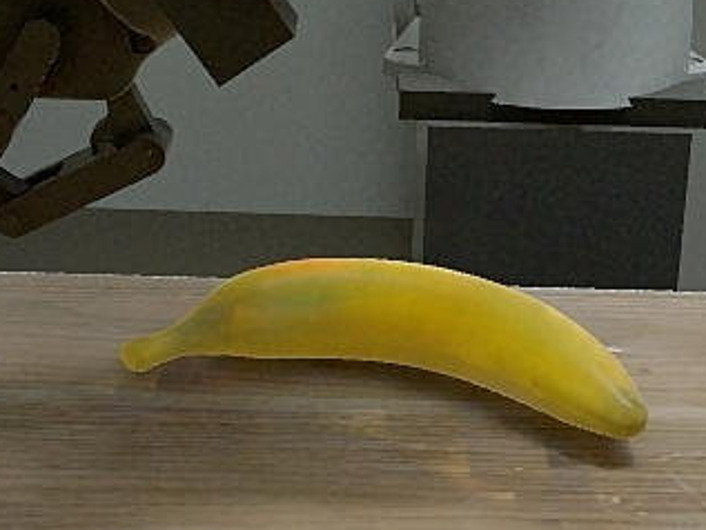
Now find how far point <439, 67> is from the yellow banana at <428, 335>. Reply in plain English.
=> The actual distance between the yellow banana at <428, 335> and point <439, 67> is close to 0.368 metres.
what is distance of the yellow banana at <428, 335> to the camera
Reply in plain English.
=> From the lens, the yellow banana at <428, 335> is about 0.581 metres away.
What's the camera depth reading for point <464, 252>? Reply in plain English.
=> The camera is separated from point <464, 252> by 0.921 metres.
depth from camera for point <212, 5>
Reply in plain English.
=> Point <212, 5> lies at roughly 0.458 metres from the camera.
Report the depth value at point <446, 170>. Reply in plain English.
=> The depth at point <446, 170> is 0.904 metres.
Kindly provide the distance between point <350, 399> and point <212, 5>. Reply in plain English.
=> Measured in 3D, the distance from point <350, 399> to point <212, 5> is 0.170 metres.
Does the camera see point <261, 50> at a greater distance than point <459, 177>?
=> nope
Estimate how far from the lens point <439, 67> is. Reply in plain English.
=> From the lens, point <439, 67> is about 0.925 metres away.
